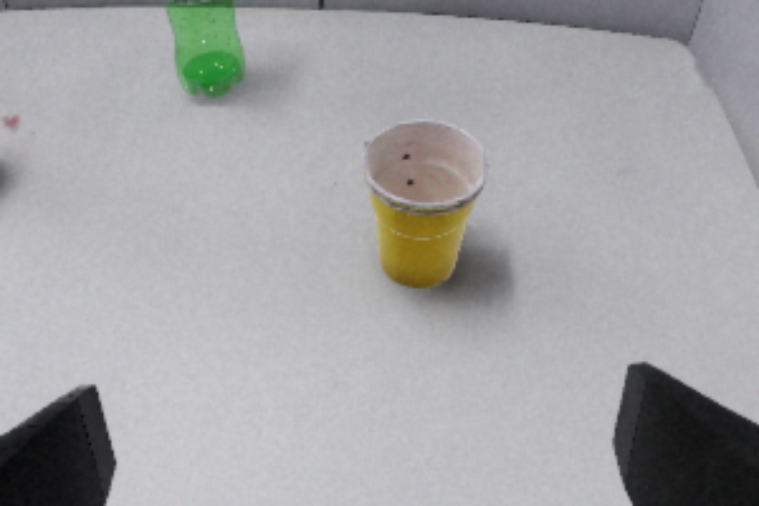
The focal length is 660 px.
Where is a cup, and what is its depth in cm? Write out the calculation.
Location: (428, 165)
Opposite edges: (361, 164), (487, 164)
Span in pixels = 487 − 361 = 126 px
Actual span ≈ 7.3 cm
Depth = focal length × actual span / span in pixels = 660 × 7.3 / 126 = 38.2 cm
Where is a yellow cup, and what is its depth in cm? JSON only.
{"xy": [426, 239], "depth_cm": 37.7}
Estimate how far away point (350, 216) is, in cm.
46.5
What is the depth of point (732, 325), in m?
0.403
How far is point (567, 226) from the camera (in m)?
0.464
